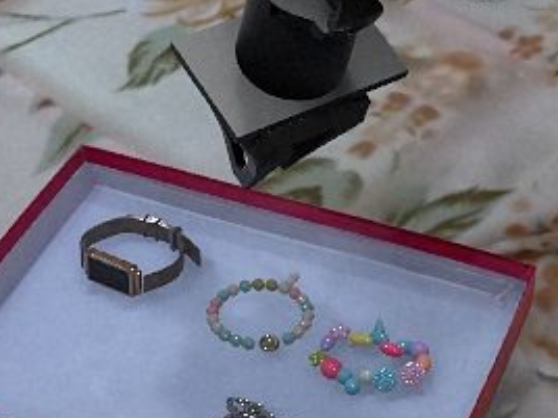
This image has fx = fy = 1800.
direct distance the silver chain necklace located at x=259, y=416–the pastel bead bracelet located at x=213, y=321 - 3 inches.
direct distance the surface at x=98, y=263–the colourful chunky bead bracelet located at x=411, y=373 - 8 inches.
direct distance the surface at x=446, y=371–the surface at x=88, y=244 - 9 inches.
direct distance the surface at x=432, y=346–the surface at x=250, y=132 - 8 inches.
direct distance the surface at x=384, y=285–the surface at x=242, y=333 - 3 inches.
